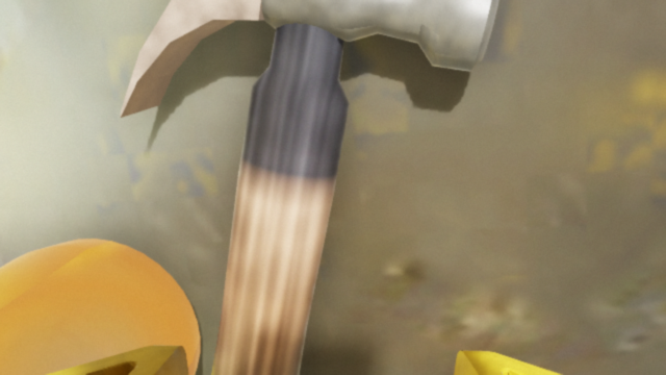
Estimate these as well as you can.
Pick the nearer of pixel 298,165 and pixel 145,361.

pixel 145,361

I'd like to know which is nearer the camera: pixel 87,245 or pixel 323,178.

pixel 323,178

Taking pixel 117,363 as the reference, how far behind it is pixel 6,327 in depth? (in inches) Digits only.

2.3

